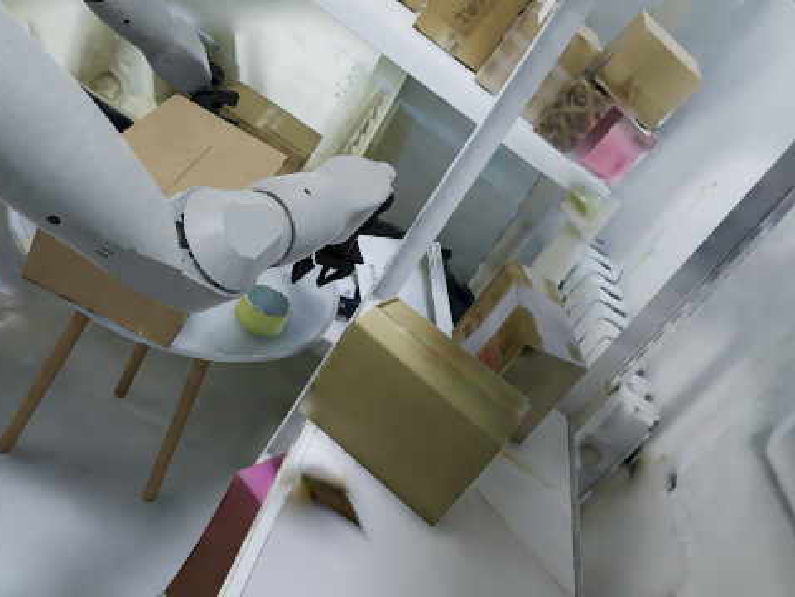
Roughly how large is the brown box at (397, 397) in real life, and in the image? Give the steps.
Actual size ≈ 19.5 cm
Endpoints: (334, 347), (485, 467)
Size in the image = √((485 − 334)² + (467 − 347)²) = 193 px
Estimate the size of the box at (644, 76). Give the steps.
Actual size ≈ 15.7 cm
Endpoints: (615, 105), (677, 44)
Size in the image = √((677 − 615)² + (105 − 44)²) = 87 px
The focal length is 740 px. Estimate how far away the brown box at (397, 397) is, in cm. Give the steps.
Distance from the camera = focal length × actual size ÷ size in the image = 740 × 19.5 ÷ 193 = 74.8 cm
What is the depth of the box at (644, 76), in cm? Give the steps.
Distance from the camera = focal length × actual size ÷ size in the image = 740 × 15.7 ÷ 87 = 133.5 cm
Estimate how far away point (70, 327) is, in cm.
136.9
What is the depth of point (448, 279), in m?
1.885
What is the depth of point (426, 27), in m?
1.368
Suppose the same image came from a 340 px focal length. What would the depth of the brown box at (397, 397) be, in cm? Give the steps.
Distance from the camera = focal length × actual size ÷ size in the image = 340 × 19.5 ÷ 193 = 34.4 cm
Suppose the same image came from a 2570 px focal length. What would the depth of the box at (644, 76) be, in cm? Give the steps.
Distance from the camera = focal length × actual size ÷ size in the image = 2570 × 15.7 ÷ 87 = 463.8 cm
